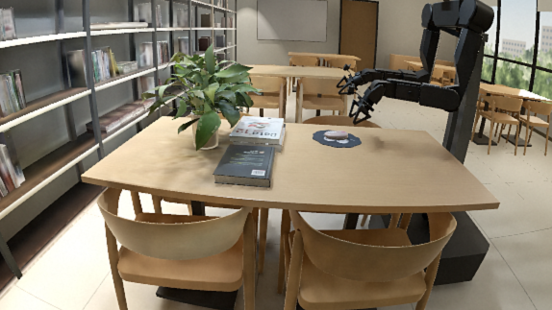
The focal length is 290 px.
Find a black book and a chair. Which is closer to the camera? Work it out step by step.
Black book: at (241, 163), depth ≈ 93.3 cm
Chair: at (147, 244), depth ≈ 72.3 cm
Comparison: 72.3 < 93.3
Closer to the camera: chair
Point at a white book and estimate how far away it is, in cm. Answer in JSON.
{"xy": [260, 131], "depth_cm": 116.2}
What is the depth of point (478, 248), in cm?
108.7
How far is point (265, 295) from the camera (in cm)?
126.7
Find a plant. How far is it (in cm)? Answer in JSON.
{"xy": [210, 82], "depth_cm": 102.5}
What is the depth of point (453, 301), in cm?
105.0
